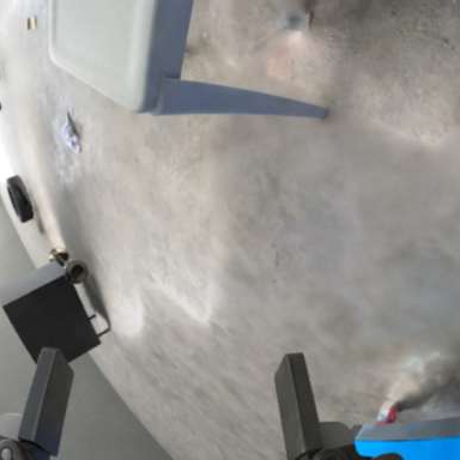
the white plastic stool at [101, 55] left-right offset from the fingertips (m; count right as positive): -0.115
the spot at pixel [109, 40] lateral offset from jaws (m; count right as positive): -0.097
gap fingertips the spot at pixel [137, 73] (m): 0.309
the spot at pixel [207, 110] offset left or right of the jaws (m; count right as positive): 0.031
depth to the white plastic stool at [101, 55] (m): 0.367
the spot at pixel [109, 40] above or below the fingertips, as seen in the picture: above
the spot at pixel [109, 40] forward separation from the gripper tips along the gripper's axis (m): 0.352
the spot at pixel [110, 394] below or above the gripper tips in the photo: below
